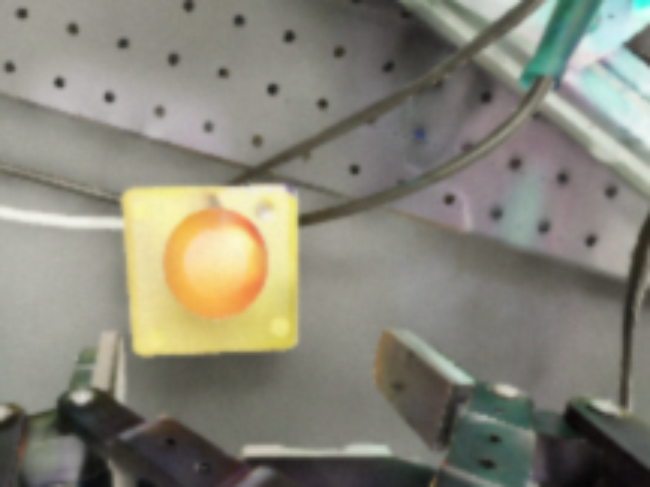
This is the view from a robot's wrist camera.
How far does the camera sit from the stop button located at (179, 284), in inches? 6 inches.
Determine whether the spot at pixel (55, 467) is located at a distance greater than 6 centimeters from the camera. Yep.
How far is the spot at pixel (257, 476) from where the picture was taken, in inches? 3 inches.
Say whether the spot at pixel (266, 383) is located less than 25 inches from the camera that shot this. Yep.
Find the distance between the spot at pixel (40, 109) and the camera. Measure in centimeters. 21 centimeters.
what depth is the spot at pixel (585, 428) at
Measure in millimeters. 124 millimeters.
